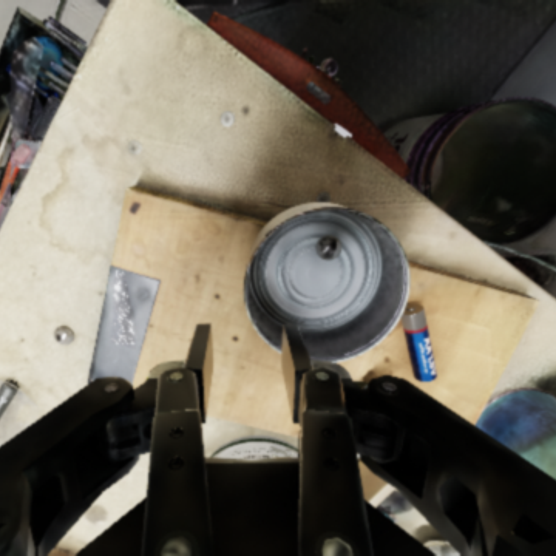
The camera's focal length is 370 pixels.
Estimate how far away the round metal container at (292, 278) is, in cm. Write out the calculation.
Actual size ≈ 9.1 cm
Edges: (247, 263), (405, 303)
Size in pixels = √((405 - 247)² + (303 - 263)²) = 163 px
Distance = focal length · actual size / size in pixels = 370 · 9.1 / 163 = 20.7 cm
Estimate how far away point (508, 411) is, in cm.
25.6
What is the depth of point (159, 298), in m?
0.231
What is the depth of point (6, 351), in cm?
26.6
